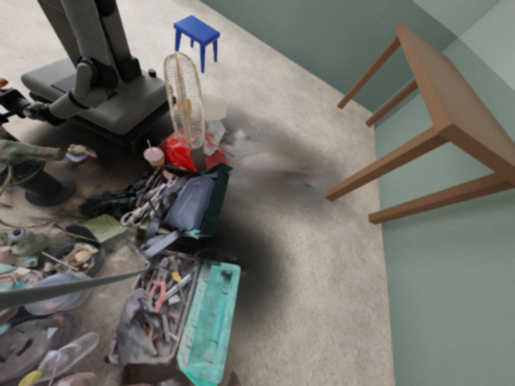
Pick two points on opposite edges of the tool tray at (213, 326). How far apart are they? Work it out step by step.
Physical size ≈ 17.9 cm
Edges: (186, 319), (230, 327)
Size in pixels = √((230 − 186)² + (327 − 319)²) = 45 px
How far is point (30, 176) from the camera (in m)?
0.574
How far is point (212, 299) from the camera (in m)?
0.753
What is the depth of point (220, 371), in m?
0.606
